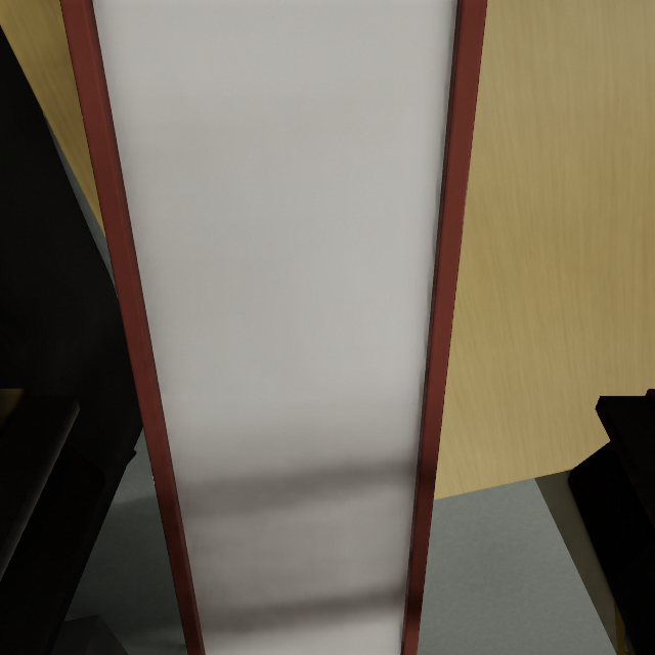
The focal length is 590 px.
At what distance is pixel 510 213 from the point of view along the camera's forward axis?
0.33m

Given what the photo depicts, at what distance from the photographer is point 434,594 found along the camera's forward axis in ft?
5.27

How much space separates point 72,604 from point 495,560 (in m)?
1.14

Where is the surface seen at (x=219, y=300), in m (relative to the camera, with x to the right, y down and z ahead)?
(-0.013, -0.003, 0.072)

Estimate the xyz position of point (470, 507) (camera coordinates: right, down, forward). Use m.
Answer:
(0.351, 0.441, 1.453)

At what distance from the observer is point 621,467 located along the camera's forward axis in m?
0.09

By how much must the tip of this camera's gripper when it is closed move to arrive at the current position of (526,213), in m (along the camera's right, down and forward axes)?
(0.109, -0.074, 0.223)

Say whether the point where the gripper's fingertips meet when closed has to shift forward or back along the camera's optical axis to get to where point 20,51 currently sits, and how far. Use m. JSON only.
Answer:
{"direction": "forward", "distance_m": 0.179}

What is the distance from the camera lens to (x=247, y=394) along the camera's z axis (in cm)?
7.8

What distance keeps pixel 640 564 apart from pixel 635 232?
11.68 inches

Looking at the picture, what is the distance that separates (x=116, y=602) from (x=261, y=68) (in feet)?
5.93

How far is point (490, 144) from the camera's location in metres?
0.31

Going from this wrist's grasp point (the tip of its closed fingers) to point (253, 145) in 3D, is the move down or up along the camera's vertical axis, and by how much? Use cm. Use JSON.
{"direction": "up", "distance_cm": 3.0}

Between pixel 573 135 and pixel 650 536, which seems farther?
pixel 573 135

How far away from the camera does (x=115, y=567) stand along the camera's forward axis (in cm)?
153.1

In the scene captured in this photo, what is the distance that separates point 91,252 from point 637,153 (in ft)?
3.19

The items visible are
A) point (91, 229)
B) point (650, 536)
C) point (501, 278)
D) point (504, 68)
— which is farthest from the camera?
point (91, 229)

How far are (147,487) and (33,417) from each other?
1419 millimetres

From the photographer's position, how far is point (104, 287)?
110.6cm

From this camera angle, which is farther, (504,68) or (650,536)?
(504,68)

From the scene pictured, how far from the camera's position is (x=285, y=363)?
0.08 m

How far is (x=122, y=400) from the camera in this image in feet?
3.52

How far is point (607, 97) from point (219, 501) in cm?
29.9

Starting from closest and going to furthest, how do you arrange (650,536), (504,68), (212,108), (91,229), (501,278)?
(212,108)
(650,536)
(504,68)
(501,278)
(91,229)

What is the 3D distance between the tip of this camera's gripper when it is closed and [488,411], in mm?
310

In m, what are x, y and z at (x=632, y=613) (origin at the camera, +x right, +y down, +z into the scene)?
(0.041, 0.039, 0.080)

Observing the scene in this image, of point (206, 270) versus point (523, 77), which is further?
point (523, 77)
